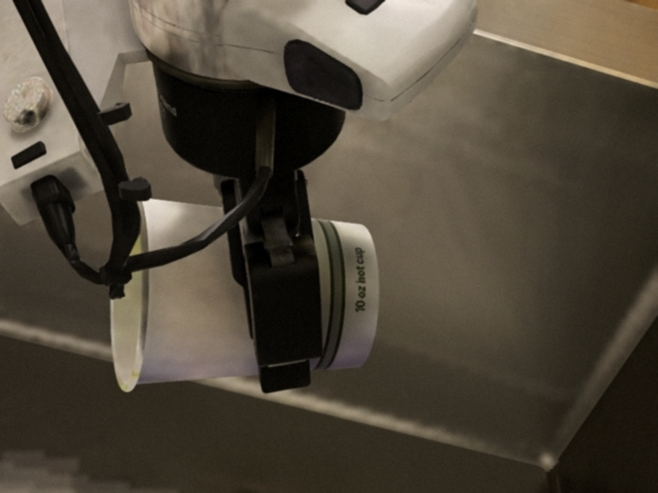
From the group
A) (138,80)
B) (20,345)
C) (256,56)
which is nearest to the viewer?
(256,56)

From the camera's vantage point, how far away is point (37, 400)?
0.878m

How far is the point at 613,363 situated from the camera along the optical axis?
924 mm

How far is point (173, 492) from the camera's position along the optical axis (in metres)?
0.866

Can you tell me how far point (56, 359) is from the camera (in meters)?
0.901

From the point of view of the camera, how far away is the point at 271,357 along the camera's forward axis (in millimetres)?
693

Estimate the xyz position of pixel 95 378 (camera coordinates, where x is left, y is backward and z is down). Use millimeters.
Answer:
(122, -901, 69)

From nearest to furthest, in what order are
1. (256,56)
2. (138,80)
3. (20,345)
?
(256,56)
(138,80)
(20,345)

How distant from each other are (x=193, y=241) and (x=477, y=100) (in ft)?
0.938

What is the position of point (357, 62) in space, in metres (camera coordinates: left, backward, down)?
(-0.010, -0.593, -0.063)

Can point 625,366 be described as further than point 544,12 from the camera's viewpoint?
Yes

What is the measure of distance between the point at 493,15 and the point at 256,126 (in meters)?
0.229

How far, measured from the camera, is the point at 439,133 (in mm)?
836

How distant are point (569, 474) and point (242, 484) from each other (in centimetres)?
18.9

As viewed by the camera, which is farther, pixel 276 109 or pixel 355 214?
pixel 355 214

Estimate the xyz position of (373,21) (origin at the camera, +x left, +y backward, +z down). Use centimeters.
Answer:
(-1.6, -60.5, -7.9)

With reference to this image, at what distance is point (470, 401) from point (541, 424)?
0.044 metres

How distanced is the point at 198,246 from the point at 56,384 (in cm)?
33.9

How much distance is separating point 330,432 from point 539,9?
0.256 m

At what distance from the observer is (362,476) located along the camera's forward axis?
36.03 inches

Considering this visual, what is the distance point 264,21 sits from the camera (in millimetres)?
600

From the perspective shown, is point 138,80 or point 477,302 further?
point 477,302

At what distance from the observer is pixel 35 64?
0.638m
